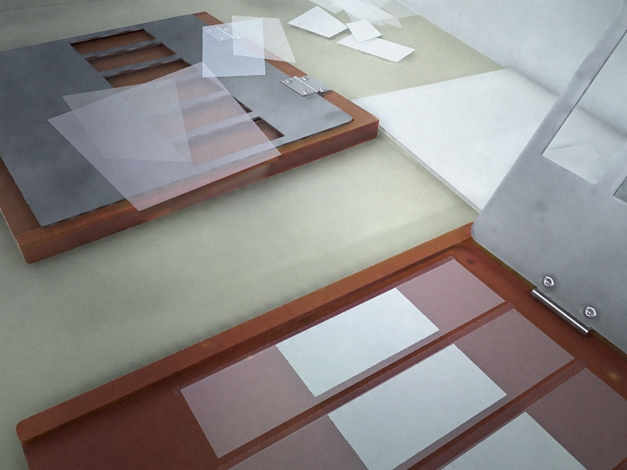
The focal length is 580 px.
- depth at the slotted board located at (571, 268) (inches): 11.9
- depth at the spot at pixel (566, 59) (inches): 20.3
- depth at the white strip located at (349, 345) (inches): 11.2
- depth at the translucent film sheet located at (127, 138) (inches): 16.6
